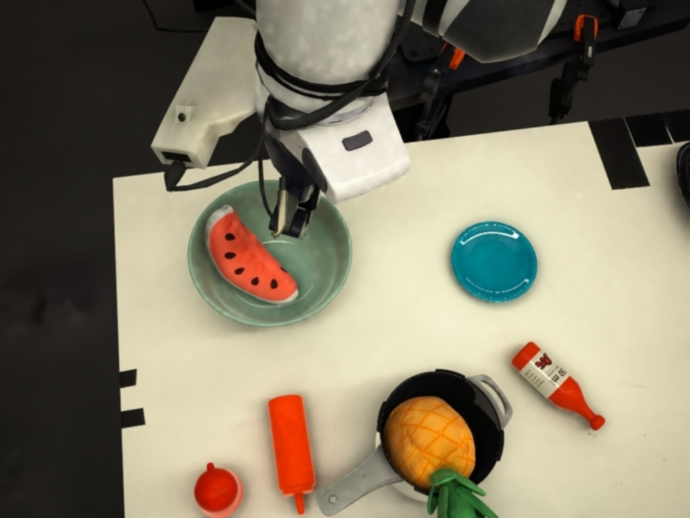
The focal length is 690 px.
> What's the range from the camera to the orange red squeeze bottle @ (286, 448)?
67.2 centimetres
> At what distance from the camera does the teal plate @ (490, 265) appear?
80.2 centimetres
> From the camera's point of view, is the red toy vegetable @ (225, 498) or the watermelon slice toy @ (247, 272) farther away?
The watermelon slice toy
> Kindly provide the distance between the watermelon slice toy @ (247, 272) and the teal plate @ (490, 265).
28.1 centimetres
